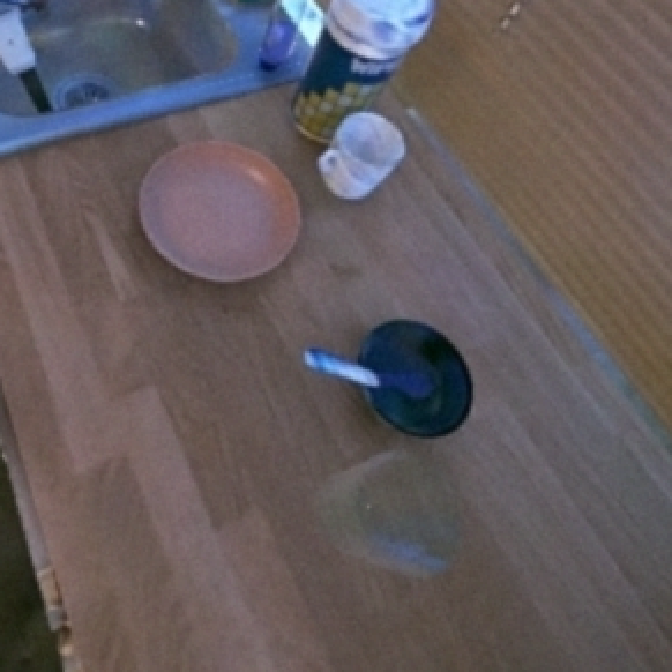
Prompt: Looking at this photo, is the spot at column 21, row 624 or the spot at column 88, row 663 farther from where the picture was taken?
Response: the spot at column 21, row 624

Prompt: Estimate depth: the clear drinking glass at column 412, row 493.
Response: 52.5 cm

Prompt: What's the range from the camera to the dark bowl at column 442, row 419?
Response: 63.1 cm

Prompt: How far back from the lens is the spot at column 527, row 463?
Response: 67.8 cm

